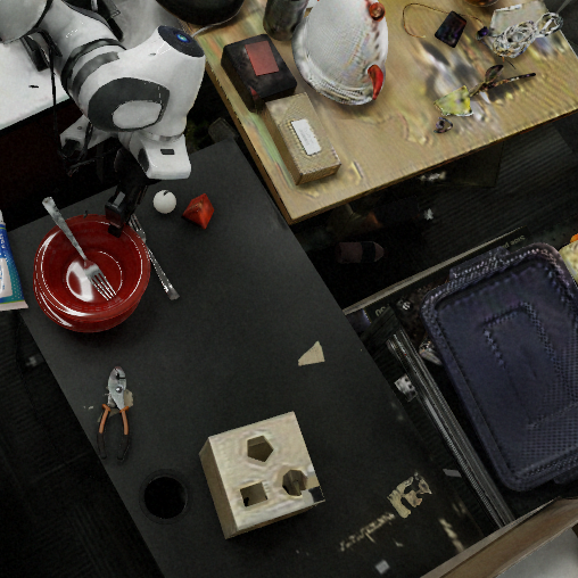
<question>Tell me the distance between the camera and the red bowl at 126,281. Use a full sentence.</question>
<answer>The distance between the lens and the red bowl at 126,281 is 4.5 feet.</answer>
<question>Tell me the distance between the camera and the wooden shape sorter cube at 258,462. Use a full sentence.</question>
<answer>The distance between the lens and the wooden shape sorter cube at 258,462 is 4.2 feet.</answer>
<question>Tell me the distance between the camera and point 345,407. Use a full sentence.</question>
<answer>The distance between the lens and point 345,407 is 4.8 feet.</answer>
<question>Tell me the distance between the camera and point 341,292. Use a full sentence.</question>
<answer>The distance between the lens and point 341,292 is 7.7 feet.</answer>
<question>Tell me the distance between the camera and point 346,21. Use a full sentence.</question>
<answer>The distance between the lens and point 346,21 is 4.9 feet.</answer>
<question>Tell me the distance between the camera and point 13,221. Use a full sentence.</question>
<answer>The distance between the lens and point 13,221 is 7.2 feet.</answer>
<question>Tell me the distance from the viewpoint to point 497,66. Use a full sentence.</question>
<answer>Judging by eye, point 497,66 is 5.8 feet from the camera.</answer>
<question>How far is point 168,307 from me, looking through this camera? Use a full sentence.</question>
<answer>From the lens, point 168,307 is about 4.8 feet away.</answer>
